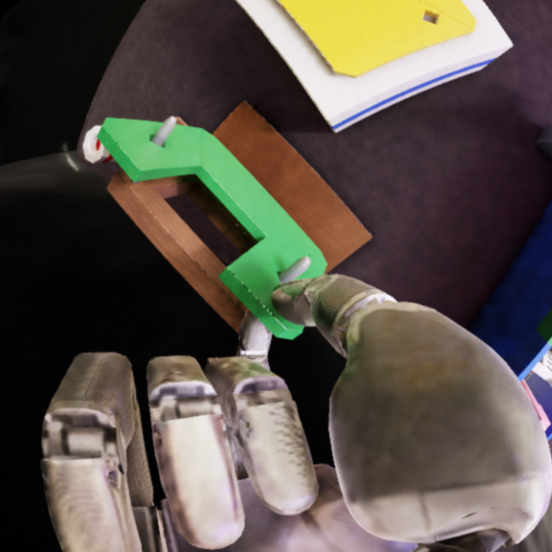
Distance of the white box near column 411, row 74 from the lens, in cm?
15.8 cm.
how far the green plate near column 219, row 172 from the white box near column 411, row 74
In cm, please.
15.1 cm.
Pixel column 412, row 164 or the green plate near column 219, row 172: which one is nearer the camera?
The green plate near column 219, row 172.
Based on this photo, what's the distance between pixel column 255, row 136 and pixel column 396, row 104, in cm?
13.9 cm.
